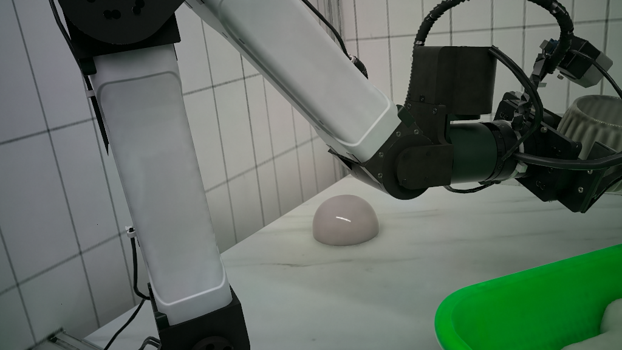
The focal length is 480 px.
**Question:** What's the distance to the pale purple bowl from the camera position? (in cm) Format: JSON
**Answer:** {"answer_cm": 76.5}

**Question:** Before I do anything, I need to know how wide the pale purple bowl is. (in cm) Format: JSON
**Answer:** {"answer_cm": 10.8}

